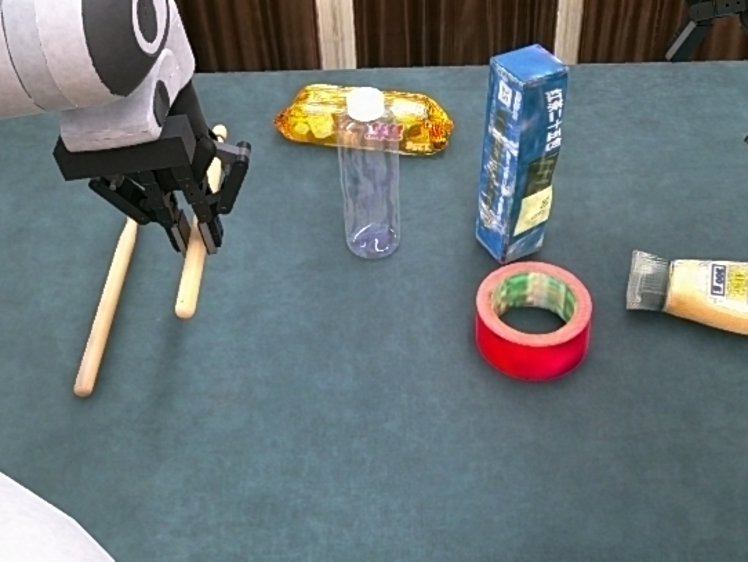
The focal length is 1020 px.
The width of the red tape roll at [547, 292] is 10.0 centimeters.
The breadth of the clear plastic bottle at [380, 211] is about 5.4 centimeters.
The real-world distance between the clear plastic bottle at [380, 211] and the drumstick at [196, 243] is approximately 20.3 centimeters.
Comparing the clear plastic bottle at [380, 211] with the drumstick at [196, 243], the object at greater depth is the clear plastic bottle.
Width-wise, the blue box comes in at 7.0 centimeters.
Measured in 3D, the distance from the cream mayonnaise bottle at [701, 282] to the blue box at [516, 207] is 17.9 centimeters.
